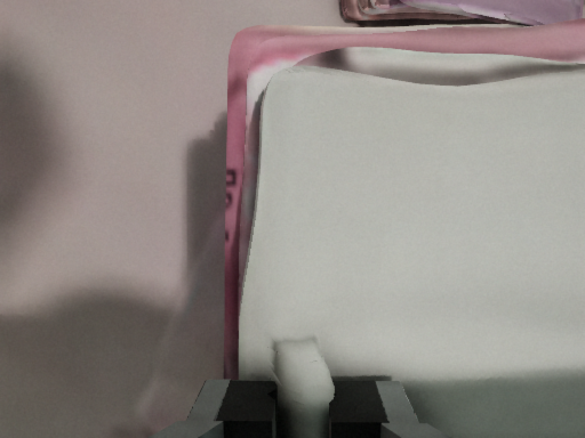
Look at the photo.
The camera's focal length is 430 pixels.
<question>How far from the camera would you say the point at (158, 213) is, in m? Answer in JSON.</question>
<answer>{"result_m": 0.222}</answer>
<question>between the point at (210, 62) and the point at (266, 245) which is further from camera
Answer in JSON.</question>
<answer>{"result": "point at (210, 62)"}</answer>
<question>Give the 3D distance separating the point at (27, 437) and the point at (210, 62). Give it in m. Answer in JSON.</question>
<answer>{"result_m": 0.215}</answer>
